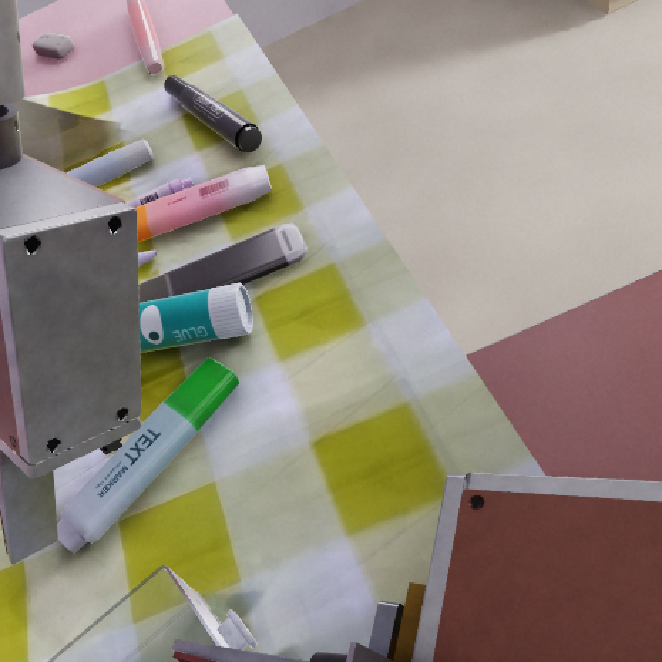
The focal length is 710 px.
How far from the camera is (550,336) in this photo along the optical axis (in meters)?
0.818

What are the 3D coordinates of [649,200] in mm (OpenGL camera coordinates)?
(558, 229, -1327)

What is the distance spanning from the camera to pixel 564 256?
4.236 ft

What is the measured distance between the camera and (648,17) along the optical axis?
64.73 inches

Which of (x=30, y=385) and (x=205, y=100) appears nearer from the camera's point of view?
(x=30, y=385)

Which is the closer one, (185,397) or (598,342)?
(185,397)

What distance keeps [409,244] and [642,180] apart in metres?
0.427

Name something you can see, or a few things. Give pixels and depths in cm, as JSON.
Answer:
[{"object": "pale blue-grey marker", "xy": [97, 174], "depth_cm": 51.8}, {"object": "pink marker", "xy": [143, 26], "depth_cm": 63.6}, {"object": "text marker highlighter", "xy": [124, 480], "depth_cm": 34.6}, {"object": "teal glue stick", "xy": [191, 312], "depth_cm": 38.8}, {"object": "pink highlighter", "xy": [148, 218], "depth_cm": 47.0}]

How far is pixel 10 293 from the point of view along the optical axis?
0.609ft

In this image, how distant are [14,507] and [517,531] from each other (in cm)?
19.8

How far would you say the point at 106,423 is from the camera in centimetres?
23.2

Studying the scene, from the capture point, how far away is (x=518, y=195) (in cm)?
140.6

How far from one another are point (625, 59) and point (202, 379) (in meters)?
1.504

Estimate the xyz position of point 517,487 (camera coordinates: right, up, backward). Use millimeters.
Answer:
(52, -45, -207)

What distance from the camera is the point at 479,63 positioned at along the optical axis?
169.0 cm

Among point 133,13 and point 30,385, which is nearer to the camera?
point 30,385

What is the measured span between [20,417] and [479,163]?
54.62 inches

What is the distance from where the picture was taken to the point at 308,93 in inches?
70.22
